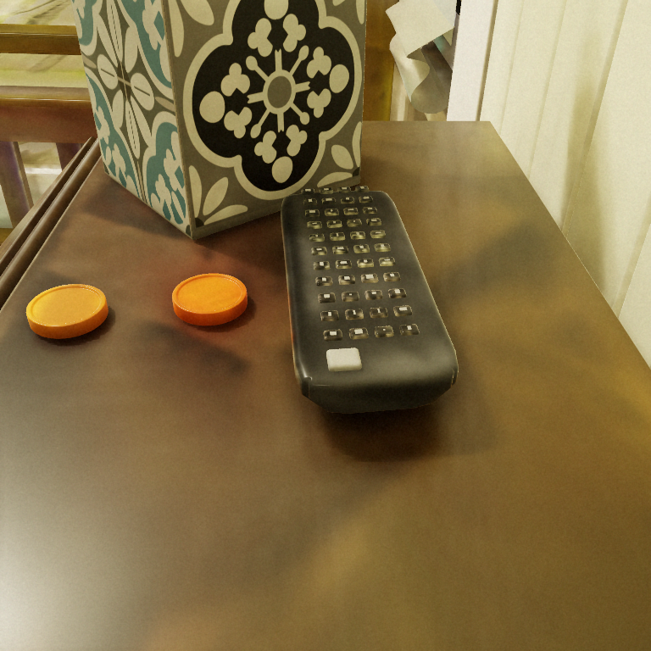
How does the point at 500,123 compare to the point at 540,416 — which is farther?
the point at 500,123

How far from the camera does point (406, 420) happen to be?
0.768 feet

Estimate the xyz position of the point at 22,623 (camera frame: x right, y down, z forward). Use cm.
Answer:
(-7.8, 7.7, 17.3)

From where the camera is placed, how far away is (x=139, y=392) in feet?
0.804

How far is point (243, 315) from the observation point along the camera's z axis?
28.5 centimetres

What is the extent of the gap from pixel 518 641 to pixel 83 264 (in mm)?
246

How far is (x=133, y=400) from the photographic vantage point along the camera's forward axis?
242mm

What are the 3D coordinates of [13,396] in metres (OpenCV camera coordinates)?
(-0.113, 0.026, 0.243)

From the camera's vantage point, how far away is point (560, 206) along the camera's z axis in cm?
41.3

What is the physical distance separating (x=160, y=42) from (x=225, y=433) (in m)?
0.171

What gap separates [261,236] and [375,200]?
0.202ft

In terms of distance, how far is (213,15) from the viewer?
0.287 metres

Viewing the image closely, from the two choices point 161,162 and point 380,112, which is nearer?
point 161,162

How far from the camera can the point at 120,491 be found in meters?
0.208

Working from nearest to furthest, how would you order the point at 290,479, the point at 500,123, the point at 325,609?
the point at 325,609 < the point at 290,479 < the point at 500,123

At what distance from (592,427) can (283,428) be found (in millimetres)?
107

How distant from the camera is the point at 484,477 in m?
0.214
